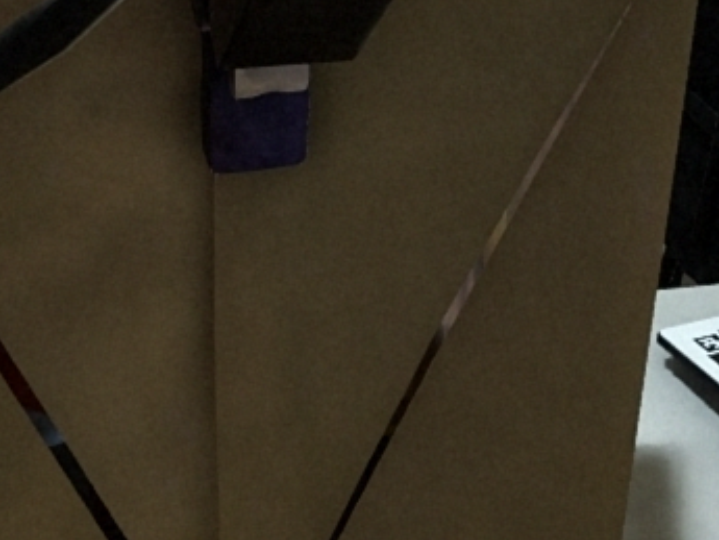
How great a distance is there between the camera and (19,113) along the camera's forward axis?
1.102 ft

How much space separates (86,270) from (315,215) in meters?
0.054

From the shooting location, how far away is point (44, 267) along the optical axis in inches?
14.48

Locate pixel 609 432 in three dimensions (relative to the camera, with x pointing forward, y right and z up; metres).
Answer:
(0.421, 0.066, -0.043)

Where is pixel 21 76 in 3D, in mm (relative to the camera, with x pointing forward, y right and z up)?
(177, -37, 21)

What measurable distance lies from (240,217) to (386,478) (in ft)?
0.333

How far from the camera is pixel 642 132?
1.222ft

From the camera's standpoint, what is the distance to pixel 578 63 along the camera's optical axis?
0.364m

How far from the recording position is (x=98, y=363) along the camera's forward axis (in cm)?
38.9

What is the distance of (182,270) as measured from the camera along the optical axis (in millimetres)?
375

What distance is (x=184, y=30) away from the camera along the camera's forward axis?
1.086 feet

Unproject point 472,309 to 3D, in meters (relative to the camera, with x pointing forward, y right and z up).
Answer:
(0.404, 0.028, -0.010)

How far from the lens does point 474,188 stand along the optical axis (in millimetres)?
381

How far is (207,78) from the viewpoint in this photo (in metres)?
0.335
